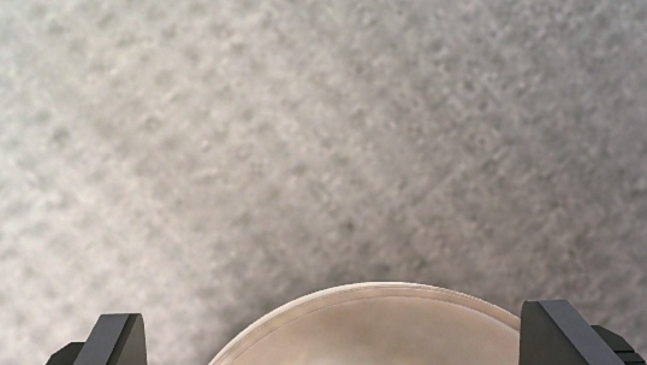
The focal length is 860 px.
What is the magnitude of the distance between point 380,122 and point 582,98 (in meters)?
0.06

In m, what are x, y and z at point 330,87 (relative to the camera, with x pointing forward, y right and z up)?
(0.261, 0.002, 0.029)

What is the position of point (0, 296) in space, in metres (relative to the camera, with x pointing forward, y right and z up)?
(0.250, -0.096, -0.034)

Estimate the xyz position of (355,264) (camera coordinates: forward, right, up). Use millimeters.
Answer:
(263, 10, -25)

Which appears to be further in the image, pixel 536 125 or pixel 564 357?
pixel 536 125

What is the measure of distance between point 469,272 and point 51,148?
13.2 cm

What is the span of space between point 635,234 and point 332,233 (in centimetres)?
9.6

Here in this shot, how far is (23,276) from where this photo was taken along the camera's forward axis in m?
0.25

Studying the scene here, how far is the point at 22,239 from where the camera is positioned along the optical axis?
0.820 feet

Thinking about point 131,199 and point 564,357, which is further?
point 131,199

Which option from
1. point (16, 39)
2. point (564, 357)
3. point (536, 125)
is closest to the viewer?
point (564, 357)

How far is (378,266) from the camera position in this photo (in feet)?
0.87

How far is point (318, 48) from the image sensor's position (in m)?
0.26

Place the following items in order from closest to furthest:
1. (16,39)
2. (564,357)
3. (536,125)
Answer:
(564,357) < (16,39) < (536,125)

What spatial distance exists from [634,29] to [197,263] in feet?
0.50

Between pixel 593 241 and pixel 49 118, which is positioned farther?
pixel 593 241

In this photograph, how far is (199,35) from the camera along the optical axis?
0.838ft

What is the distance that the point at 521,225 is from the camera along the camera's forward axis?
0.884 ft

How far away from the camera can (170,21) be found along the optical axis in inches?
10.01

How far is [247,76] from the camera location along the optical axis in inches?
10.14

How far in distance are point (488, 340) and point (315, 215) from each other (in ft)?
0.21

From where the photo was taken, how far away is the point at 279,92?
0.849 ft

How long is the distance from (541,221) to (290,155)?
8.1 cm
